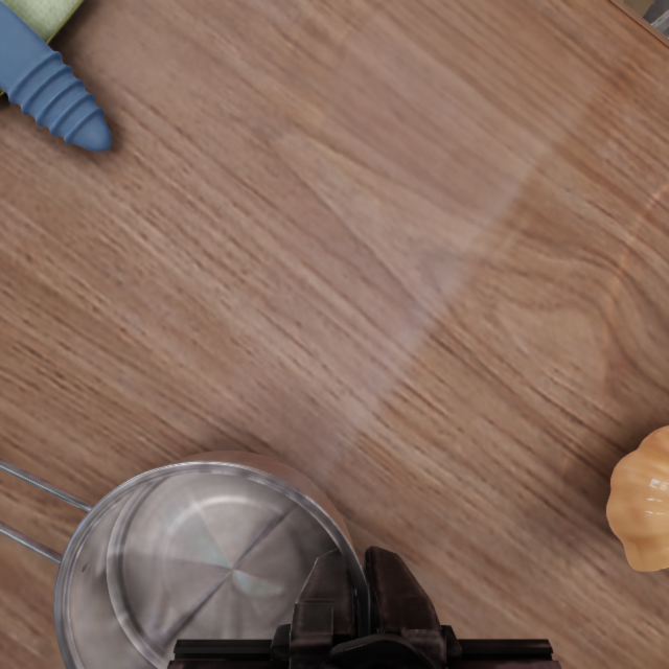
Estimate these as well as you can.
The horizontal offset in the image from the tool tip to the spoon is 11 centimeters left.
For the arm to point straight at the spoon, its up/down shift in the gripper's own frame is 17 centimeters up.
